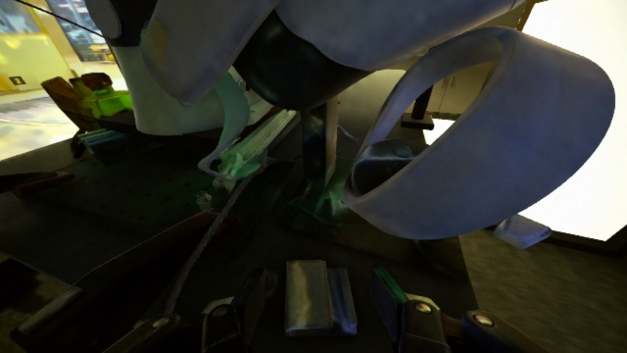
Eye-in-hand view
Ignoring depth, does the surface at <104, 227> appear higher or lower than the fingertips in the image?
higher

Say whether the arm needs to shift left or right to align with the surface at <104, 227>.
left

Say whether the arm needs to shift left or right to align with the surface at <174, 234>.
left

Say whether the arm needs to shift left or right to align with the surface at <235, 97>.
left

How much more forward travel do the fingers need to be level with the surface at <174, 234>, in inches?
0.3

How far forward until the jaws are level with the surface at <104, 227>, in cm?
6.1

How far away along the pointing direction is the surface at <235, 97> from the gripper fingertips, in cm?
4.6

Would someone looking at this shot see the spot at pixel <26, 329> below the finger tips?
yes

